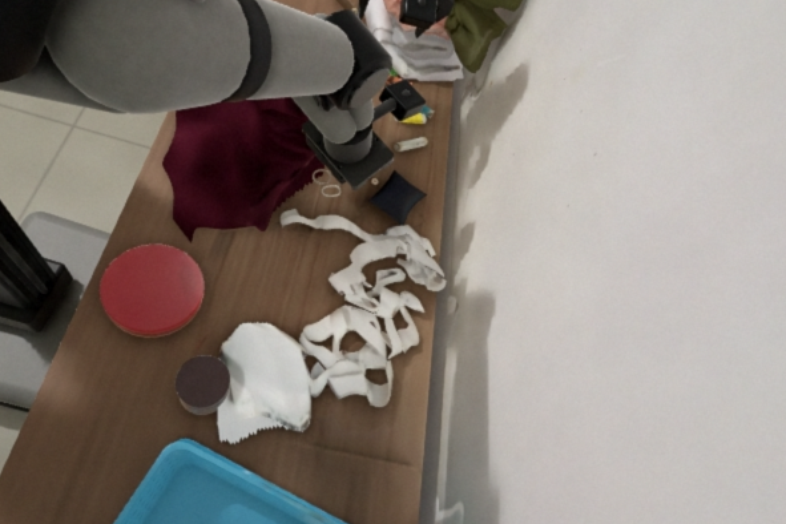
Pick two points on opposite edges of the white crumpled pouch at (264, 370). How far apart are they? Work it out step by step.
Physical span: about 12.0 cm
Edges: (264, 323), (264, 426)
Span in pixels = 426 - 323 = 103 px
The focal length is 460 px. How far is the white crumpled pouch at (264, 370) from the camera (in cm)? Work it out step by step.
Distance from the camera = focal length * physical span / span in pixels = 460 * 12.0 / 103 = 53.6 cm
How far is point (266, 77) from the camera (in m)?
0.278
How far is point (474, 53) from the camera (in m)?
0.788
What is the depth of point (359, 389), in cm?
55.9
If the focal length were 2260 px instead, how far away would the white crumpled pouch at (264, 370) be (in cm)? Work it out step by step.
Distance from the camera = focal length * physical span / span in pixels = 2260 * 12.0 / 103 = 263.3 cm
